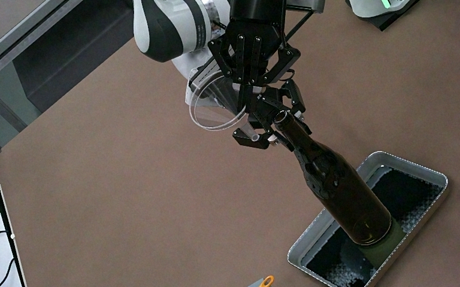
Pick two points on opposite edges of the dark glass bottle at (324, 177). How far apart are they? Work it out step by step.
True span ≈ 7.6 cm
Edges: (310, 190), (346, 160)
Span in the image = √((346 - 310)² + (190 - 160)²) = 47 px
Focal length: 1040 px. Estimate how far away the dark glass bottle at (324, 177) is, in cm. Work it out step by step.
Depth = focal length · true span / span in the image = 1040 · 7.6 / 47 = 168.2 cm
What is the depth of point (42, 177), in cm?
258.9
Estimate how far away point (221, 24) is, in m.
1.75
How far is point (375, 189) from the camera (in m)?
1.83
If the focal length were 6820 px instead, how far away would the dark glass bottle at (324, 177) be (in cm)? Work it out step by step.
Depth = focal length · true span / span in the image = 6820 · 7.6 / 47 = 1102.8 cm
